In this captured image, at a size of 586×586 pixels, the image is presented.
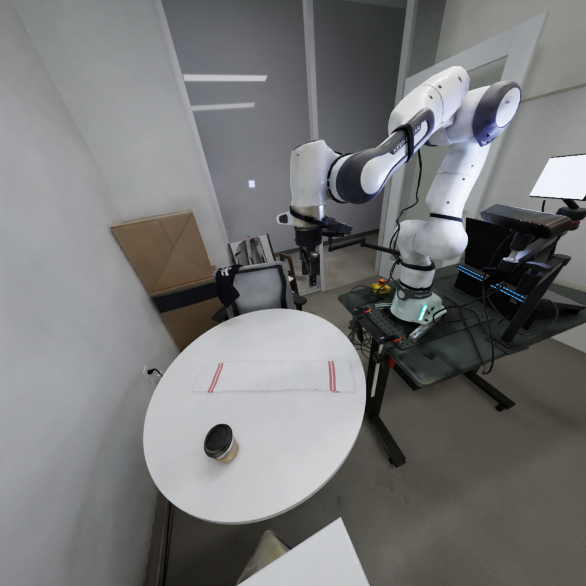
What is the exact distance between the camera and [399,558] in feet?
2.783

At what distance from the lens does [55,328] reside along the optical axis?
0.761 metres

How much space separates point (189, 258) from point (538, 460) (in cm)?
256.8

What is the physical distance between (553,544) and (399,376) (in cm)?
87.4

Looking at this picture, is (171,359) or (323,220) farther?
(171,359)

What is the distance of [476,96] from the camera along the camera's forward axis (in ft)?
1.534

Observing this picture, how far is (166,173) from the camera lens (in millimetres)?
1591

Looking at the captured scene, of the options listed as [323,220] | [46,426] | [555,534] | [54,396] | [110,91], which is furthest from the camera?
[110,91]

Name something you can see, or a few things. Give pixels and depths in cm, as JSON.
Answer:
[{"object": "white towel", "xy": [210, 379], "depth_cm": 85.1}, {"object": "tall cardboard box", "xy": [176, 240], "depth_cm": 151.5}]

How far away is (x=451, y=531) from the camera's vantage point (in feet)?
2.934

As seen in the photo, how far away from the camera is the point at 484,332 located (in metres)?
0.763

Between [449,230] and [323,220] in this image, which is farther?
[449,230]

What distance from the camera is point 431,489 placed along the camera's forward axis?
1.016m

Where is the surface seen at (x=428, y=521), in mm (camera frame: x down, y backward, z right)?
(1088, -928, 648)

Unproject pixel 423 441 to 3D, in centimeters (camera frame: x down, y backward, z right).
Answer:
(90.8, -119.0, 80.0)

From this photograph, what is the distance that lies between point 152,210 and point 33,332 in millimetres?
1333

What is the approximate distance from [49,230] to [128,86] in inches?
47.88

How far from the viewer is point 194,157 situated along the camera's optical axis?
5.284ft
